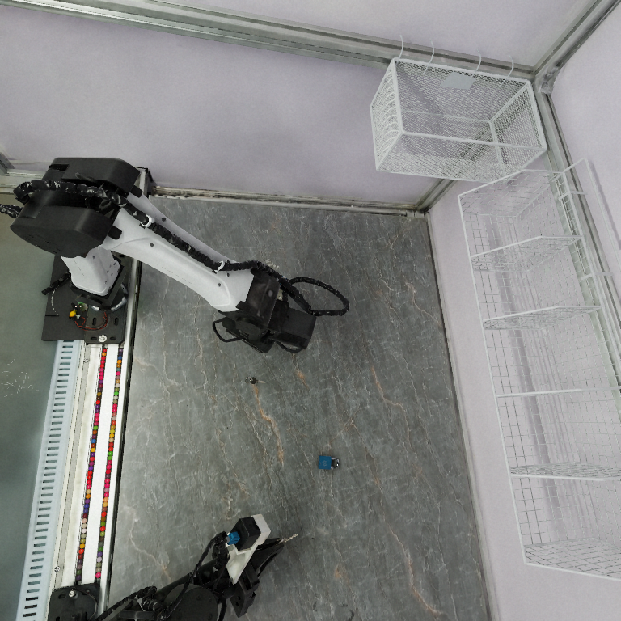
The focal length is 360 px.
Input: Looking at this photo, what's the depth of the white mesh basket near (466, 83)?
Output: 0.621 m.
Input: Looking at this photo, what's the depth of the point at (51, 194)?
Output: 0.376 m.
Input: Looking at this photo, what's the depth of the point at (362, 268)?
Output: 0.891 m.
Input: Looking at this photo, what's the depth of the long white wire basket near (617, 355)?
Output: 0.485 m.
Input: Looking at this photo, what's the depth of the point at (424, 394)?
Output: 0.827 m.
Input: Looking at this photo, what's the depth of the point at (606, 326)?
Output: 0.507 m.
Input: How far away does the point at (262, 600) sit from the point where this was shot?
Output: 0.648 m.
